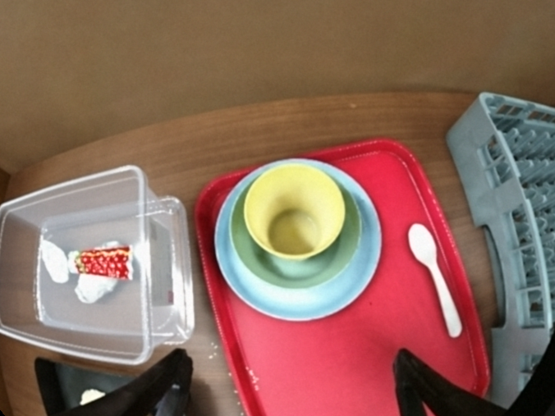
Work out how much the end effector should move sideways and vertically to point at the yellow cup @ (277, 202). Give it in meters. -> 0.015 m to the left, 0.021 m up
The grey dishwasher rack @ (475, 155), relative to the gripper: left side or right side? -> Right
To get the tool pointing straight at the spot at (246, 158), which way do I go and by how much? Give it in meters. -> 0.064 m to the left, 0.048 m up
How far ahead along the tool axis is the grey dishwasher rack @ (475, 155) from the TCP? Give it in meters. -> 0.229 m
